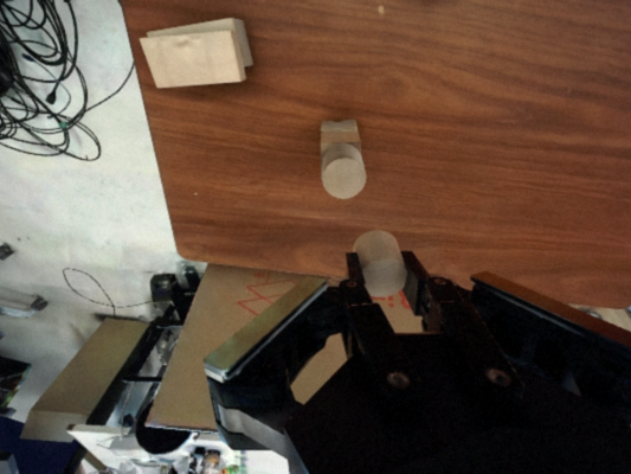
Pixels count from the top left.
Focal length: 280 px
Of point column 335, row 359 and the wooden cylinder block near column 380, row 274, the one farther from the camera is point column 335, row 359.
The range from the camera to the flat wooden block near column 168, row 53 is 18.3 centimeters.
The camera depth at point column 455, row 322 is 9.0 centimeters.
